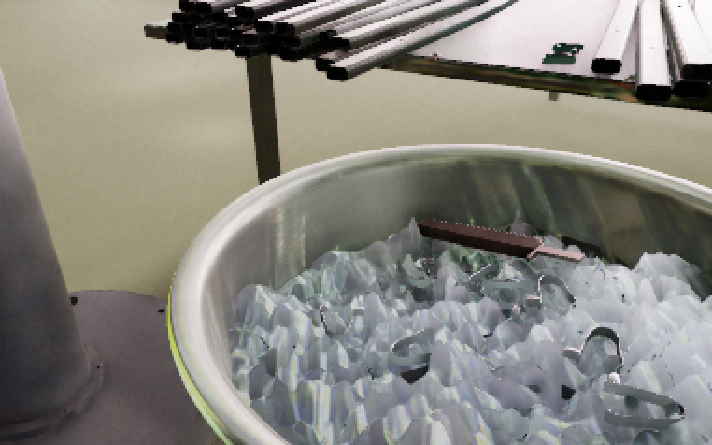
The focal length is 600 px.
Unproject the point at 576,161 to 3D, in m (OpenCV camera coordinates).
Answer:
(0.174, -0.048, 0.496)

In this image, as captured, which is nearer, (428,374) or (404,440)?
(404,440)

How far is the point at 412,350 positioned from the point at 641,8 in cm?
71.5

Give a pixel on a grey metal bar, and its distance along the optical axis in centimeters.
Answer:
(456, 4), 87.8 centimeters

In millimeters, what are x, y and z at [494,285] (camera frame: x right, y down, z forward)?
(94, 43, 420)

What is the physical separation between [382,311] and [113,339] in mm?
695

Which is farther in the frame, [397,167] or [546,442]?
[397,167]

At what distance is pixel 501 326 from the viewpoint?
0.384 metres

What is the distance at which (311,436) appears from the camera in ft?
0.990

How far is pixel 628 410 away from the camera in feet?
0.961

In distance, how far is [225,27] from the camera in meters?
0.788

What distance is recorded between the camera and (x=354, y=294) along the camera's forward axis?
0.452 metres

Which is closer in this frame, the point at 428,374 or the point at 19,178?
the point at 428,374

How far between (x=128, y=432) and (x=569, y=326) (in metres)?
0.632

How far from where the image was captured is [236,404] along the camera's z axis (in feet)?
0.832

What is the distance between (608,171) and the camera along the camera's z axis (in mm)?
483

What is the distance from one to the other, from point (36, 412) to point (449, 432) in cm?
70.5

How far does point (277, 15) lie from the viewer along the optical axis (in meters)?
0.748
